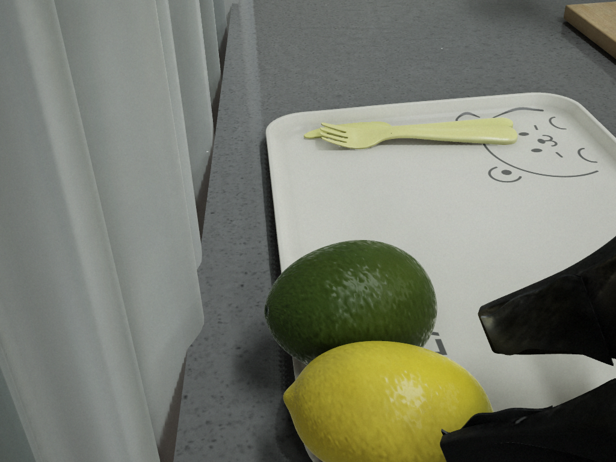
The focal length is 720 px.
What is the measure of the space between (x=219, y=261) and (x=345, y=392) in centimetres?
18.8

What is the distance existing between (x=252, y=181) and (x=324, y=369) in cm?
26.3

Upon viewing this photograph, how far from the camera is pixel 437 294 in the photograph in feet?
1.340

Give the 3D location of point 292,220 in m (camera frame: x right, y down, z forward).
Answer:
(-0.010, -0.007, 0.478)

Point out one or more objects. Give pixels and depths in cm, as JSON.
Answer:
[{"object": "light yellow fork", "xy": [483, 135], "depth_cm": 55.6}]

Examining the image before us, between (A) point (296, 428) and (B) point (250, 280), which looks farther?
(B) point (250, 280)

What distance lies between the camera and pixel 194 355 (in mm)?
379

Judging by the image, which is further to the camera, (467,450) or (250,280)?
(250,280)

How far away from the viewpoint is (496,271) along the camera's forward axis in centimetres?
42.4

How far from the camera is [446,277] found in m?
0.422

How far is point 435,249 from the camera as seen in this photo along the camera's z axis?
1.459 feet

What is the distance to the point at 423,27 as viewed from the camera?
0.807 meters

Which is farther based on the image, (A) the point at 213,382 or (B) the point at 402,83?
(B) the point at 402,83

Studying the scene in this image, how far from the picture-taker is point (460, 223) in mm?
468

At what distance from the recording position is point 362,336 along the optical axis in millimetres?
319

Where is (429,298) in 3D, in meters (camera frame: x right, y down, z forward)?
(0.057, 0.032, 0.337)

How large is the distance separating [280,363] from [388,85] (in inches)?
14.83

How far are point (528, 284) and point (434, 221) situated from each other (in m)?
0.082
